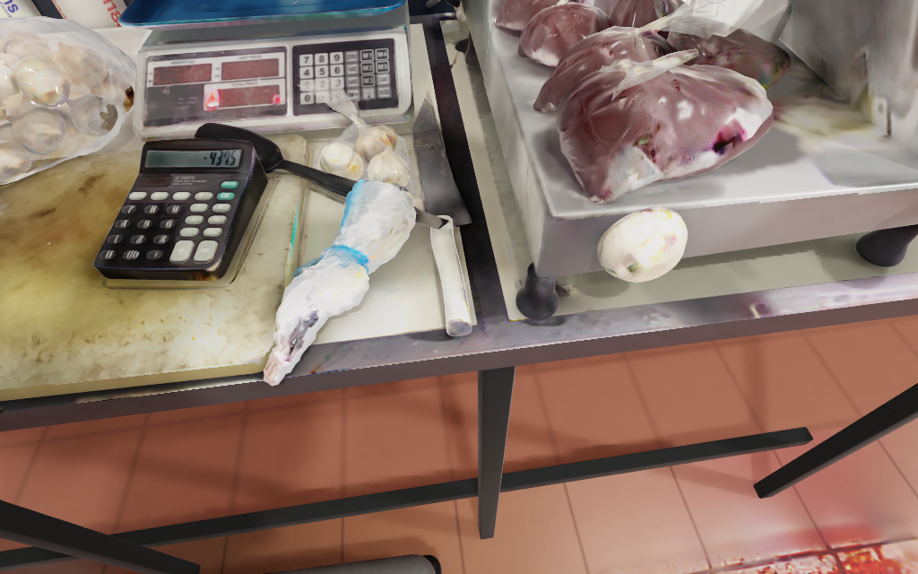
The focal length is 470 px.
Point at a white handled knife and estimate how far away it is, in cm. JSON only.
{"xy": [446, 251], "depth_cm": 41.6}
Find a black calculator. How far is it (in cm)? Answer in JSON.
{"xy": [163, 219], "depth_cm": 42.1}
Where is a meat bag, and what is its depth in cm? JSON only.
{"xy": [692, 110], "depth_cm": 29.7}
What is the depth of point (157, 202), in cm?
43.2
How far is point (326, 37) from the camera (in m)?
0.551
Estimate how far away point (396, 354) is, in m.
0.377
